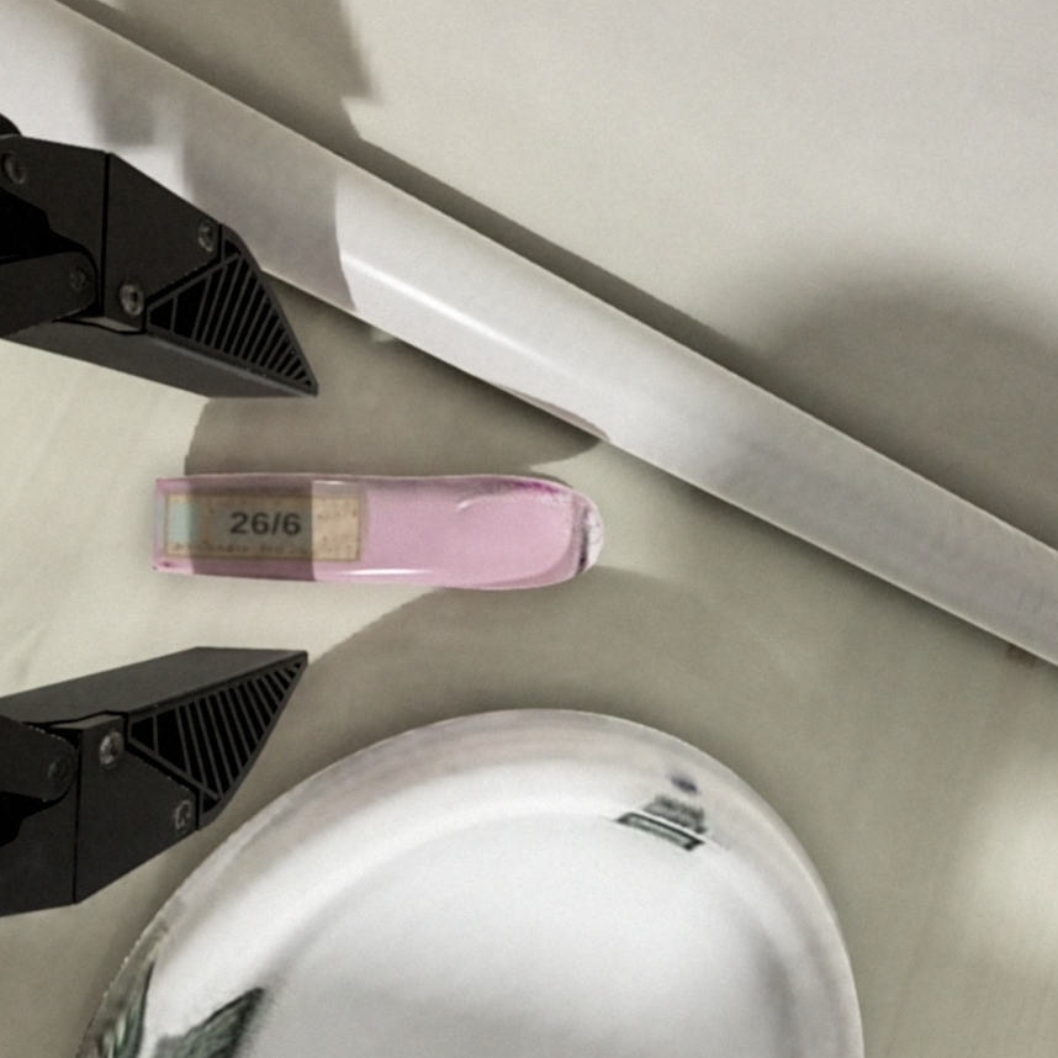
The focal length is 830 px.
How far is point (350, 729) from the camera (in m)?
0.234
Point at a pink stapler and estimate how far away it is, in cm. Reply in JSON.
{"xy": [454, 532], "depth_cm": 19.5}
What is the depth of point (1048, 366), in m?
0.233
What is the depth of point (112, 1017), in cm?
18.2
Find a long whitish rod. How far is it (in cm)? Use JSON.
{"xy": [485, 318], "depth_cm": 21.4}
